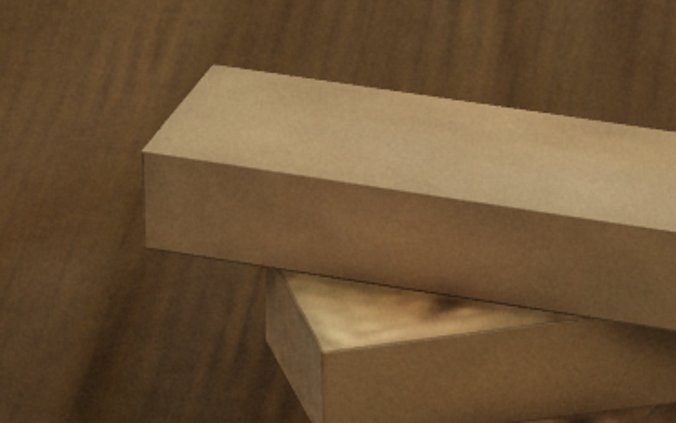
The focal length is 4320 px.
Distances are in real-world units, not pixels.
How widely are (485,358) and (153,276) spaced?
17.7 cm

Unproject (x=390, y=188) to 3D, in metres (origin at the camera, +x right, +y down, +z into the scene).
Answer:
(0.007, -0.003, 0.555)

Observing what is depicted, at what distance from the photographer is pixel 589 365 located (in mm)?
558

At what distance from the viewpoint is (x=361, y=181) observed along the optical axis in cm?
55.6

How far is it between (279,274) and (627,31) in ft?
0.847

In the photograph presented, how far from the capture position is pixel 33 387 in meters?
0.688

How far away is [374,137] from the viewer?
568mm

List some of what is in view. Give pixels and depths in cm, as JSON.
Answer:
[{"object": "rectangular block", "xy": [558, 245], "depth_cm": 55.0}, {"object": "small wooden block", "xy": [347, 376], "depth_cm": 54.8}]

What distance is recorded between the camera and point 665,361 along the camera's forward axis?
560 millimetres

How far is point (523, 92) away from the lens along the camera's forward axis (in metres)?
0.788

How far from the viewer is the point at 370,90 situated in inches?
22.86

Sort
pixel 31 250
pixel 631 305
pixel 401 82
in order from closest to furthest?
1. pixel 631 305
2. pixel 31 250
3. pixel 401 82

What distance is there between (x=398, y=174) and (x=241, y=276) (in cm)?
16.7

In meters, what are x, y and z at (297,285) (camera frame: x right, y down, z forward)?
(-0.005, 0.010, 0.561)

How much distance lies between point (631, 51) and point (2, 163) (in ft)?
0.405

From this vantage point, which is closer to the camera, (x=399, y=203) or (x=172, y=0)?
(x=399, y=203)

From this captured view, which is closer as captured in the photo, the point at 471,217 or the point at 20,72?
the point at 471,217

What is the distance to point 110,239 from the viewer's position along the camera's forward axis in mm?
734
